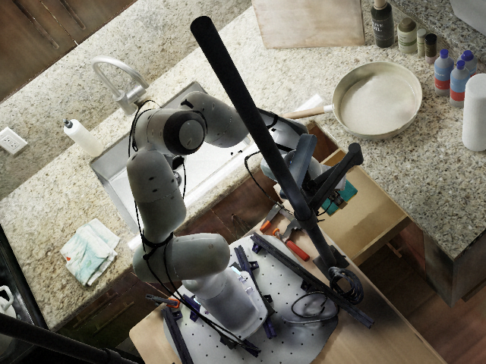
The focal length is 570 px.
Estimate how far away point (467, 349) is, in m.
2.266
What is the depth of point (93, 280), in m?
1.892
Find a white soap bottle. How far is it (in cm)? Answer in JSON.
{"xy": [84, 142], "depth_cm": 206.6}
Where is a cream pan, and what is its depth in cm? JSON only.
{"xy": [397, 102], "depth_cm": 186.0}
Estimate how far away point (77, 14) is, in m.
1.513
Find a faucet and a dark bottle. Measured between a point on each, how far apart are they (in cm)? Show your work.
Faucet: at (112, 60), depth ≈ 184.8 cm
Dark bottle: at (385, 26), depth ≈ 187.9 cm
Gap across the image ≈ 90.6 cm
Depth gap = 187.9 - 184.8 = 3.1 cm
Distance = √(gap across the image² + depth gap²) = √(90.6² + 3.1²) = 90.7 cm
